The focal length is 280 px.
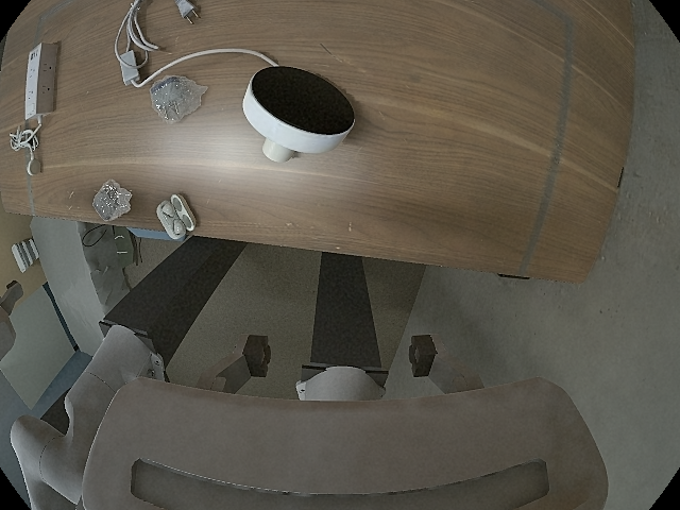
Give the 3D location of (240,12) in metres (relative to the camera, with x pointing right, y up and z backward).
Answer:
(-0.132, 0.323, -0.250)

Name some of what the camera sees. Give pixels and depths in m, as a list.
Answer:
- white round lamp (304, 108): 0.240 m
- adapter (168, 103): 0.274 m
- white cable (140, 45): 0.218 m

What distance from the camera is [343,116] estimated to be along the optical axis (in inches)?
10.47

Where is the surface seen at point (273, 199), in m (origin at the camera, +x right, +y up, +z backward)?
(-0.091, 0.076, -0.365)

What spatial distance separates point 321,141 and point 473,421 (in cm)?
24.6

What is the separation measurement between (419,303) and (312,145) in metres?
1.305

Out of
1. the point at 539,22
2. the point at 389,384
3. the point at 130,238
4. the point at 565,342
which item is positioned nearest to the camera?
the point at 539,22

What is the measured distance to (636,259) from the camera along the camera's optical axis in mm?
301

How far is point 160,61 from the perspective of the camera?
269 millimetres

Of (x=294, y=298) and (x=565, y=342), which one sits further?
(x=294, y=298)

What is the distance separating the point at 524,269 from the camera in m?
0.418

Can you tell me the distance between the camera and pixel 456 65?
286 millimetres

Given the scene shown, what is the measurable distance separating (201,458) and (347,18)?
42.2cm

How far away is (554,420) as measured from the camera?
0.234 ft

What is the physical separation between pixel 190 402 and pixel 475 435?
0.107m

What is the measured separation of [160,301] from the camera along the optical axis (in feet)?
1.887

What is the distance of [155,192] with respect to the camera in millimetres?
353

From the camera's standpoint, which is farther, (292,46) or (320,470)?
(292,46)
